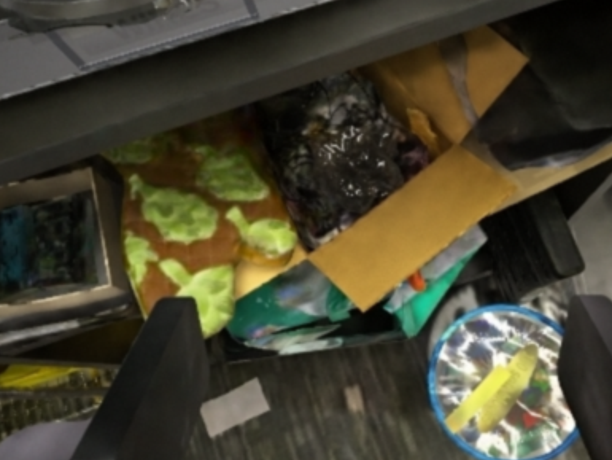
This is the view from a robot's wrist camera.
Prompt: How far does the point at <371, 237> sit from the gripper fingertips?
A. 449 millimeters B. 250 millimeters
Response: A

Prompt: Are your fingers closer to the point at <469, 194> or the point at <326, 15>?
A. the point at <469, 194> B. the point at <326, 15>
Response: B

